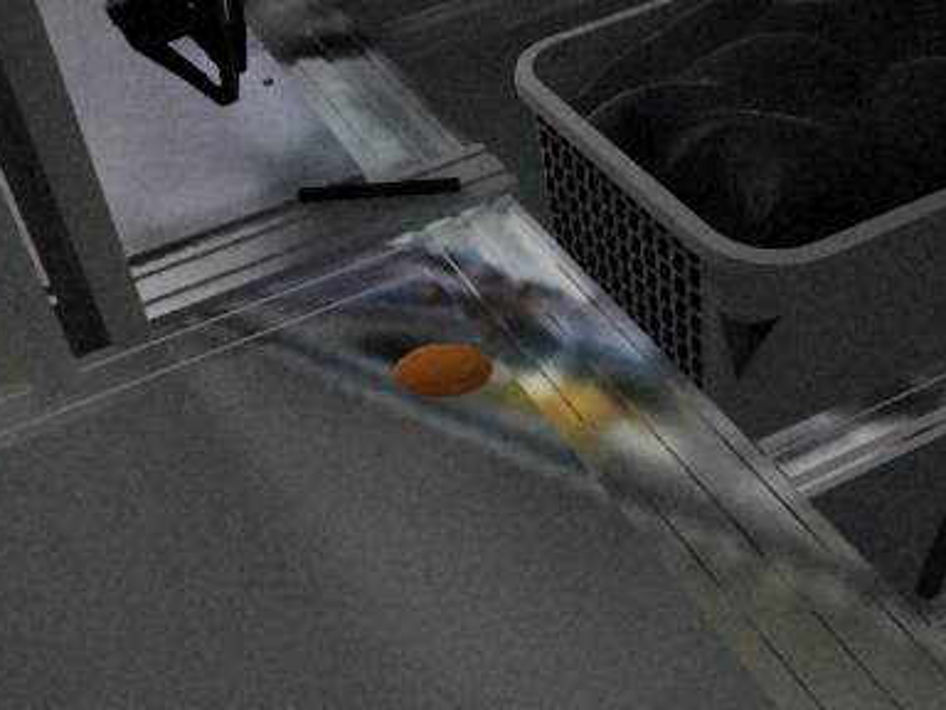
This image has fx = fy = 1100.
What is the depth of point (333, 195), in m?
0.81
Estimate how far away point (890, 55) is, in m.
0.90
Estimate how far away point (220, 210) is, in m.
0.82
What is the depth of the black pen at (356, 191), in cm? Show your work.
True span ~ 11.9 cm
Opposite edges: (298, 195), (460, 184)
Apparent span = sqrt((460 - 298)**2 + (195 - 184)**2) = 162 px
Distance = focal length * true span / apparent span = 1100 * 11.9 / 162 = 80.8 cm
